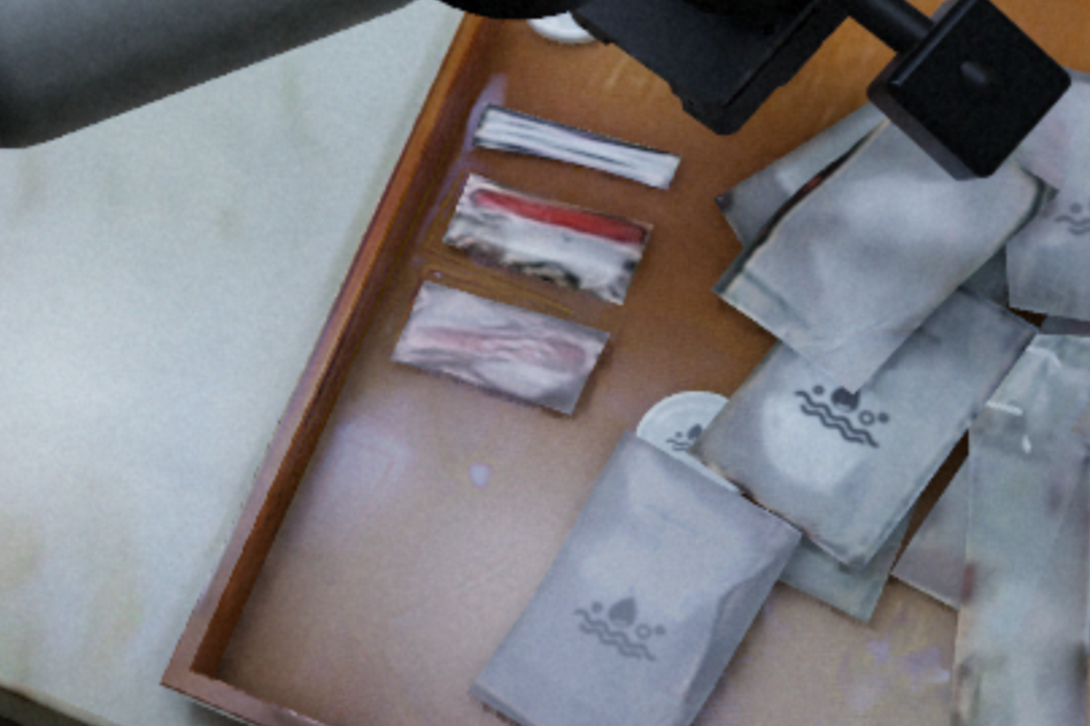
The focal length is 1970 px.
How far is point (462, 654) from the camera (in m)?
0.69
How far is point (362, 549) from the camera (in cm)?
71.0
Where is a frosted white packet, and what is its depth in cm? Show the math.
Pixel: (635, 662)
Edge pixels: (553, 563), (725, 667)
Size in pixels = √((725 − 553)² + (667 − 563)²) = 201 px
Physical size ≈ 6.8 cm
Depth = focal length × physical size / size in pixels = 1970 × 6.8 / 201 = 66.6 cm
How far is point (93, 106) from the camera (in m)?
0.45
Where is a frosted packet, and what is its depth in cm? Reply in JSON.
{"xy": [810, 257], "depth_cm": 71.0}
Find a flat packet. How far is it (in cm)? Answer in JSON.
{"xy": [856, 465], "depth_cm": 67.4}
